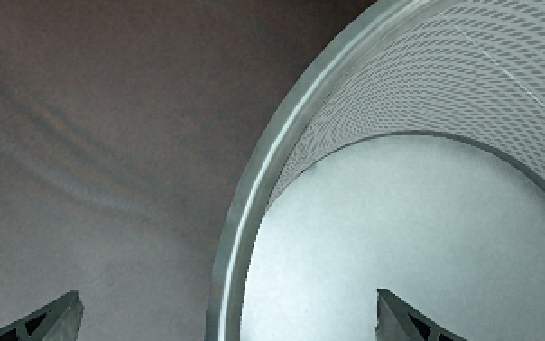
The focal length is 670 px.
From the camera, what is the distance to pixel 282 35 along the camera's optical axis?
291 millimetres

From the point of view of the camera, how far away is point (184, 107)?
28.4 cm

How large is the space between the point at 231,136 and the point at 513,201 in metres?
0.12

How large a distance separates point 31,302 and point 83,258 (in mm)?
27

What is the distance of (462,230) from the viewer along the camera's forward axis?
0.28 m

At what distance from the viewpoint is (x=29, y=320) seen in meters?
0.10

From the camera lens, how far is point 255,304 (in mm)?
270

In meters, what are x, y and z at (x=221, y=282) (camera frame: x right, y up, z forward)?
(-0.008, -0.018, 0.109)

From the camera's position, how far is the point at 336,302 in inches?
10.71

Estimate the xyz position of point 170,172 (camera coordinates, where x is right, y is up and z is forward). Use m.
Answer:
(-0.043, -0.001, 0.279)

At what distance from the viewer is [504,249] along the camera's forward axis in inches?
10.98

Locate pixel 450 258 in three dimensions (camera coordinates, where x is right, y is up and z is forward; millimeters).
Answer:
(72, -36, 277)

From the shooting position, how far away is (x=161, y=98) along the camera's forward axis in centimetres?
28.4

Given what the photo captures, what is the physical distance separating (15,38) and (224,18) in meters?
0.09

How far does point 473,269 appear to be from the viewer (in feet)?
0.91
